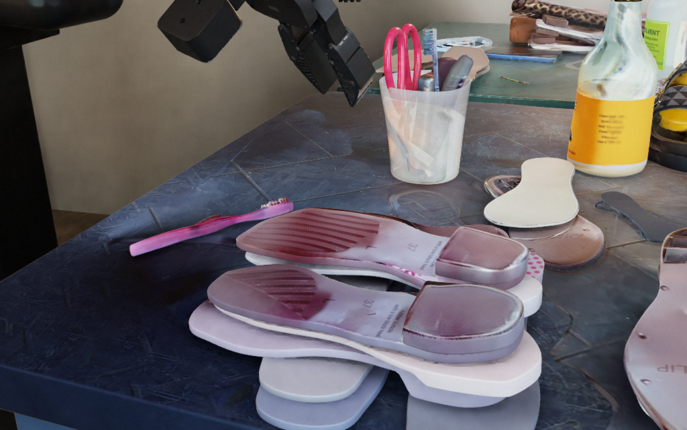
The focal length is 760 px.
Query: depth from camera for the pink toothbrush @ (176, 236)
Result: ~0.765 metres.
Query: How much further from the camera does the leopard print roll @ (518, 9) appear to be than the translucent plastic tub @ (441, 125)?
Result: ~0.829 metres.
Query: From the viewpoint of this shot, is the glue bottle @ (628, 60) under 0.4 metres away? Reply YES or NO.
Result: NO.
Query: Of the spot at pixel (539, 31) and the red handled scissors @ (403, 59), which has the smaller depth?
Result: The red handled scissors @ (403, 59).
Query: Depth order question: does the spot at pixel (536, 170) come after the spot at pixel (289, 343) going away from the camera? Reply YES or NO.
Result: YES.
